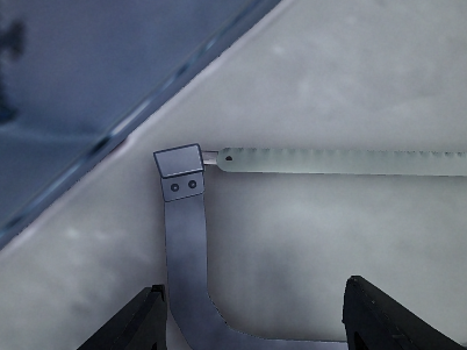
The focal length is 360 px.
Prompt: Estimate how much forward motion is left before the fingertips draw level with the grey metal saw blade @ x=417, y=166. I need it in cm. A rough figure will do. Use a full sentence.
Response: The forward offset of the grey metal saw blade @ x=417, y=166 from the gripper's fingertips along the gripper's pointing direction is 8 cm.

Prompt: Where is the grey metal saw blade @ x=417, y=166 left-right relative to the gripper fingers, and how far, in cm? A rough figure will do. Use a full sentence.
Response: Measured sideways from the fingers, the position of the grey metal saw blade @ x=417, y=166 is 8 cm to the right.

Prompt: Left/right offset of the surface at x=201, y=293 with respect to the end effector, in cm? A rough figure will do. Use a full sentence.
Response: Lining my fingers up with the surface at x=201, y=293 takes a sideways move of 2 cm to the left.

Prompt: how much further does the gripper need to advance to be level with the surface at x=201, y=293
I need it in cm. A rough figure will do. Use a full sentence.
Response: In the gripper's forward direction, the gap from the tips to the surface at x=201, y=293 measures 5 cm.

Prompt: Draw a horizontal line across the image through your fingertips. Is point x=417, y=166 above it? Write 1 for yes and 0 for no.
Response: 1.

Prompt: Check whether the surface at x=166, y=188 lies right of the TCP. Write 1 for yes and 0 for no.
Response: 0

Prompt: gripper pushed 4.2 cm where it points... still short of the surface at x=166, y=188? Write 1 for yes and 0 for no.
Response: 1

